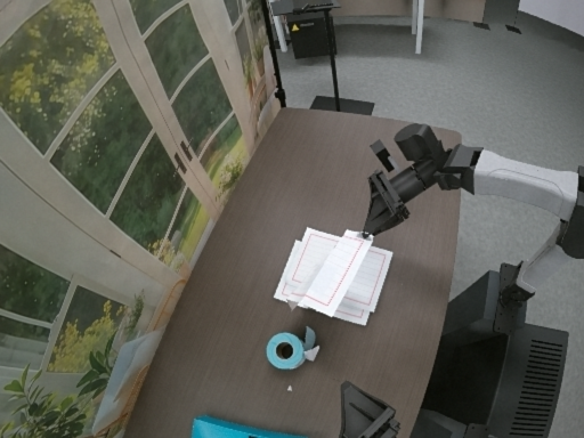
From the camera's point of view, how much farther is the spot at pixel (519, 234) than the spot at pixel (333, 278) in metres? 0.841 metres
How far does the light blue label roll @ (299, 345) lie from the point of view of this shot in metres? 0.615 metres
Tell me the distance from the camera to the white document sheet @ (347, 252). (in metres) 0.547 metres
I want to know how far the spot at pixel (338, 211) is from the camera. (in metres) 0.839 metres
